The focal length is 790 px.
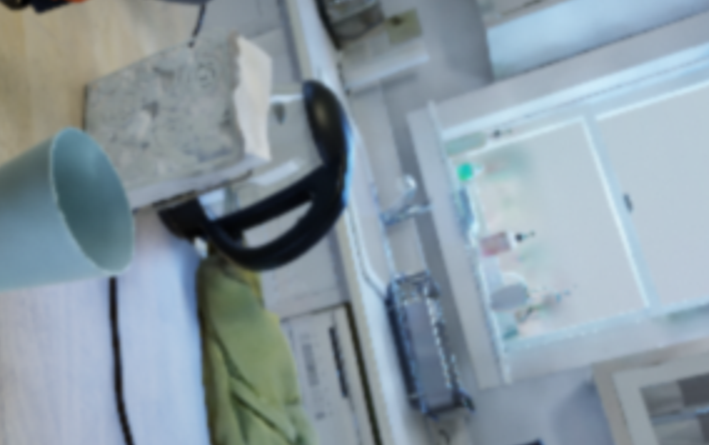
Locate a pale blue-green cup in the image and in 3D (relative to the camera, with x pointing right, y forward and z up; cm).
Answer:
[1, 238], at (-19.4, 41.4, -0.8)

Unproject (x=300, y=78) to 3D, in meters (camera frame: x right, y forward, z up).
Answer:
(-0.153, 2.209, 0.394)

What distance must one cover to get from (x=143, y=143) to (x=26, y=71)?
0.117 metres

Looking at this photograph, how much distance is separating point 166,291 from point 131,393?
163 millimetres

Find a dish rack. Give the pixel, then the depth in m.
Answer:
(430, 376), 2.087 m

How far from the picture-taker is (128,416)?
662 millimetres

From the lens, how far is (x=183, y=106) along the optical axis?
28.02 inches

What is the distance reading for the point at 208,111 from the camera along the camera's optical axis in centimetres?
70.1

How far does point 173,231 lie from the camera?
34.45 inches

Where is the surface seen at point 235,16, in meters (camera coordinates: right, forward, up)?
(-0.354, 2.344, 0.603)

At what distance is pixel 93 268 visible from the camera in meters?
0.422

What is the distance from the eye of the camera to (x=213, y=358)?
2.774 feet

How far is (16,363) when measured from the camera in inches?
20.84

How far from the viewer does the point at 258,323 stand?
2.848 feet
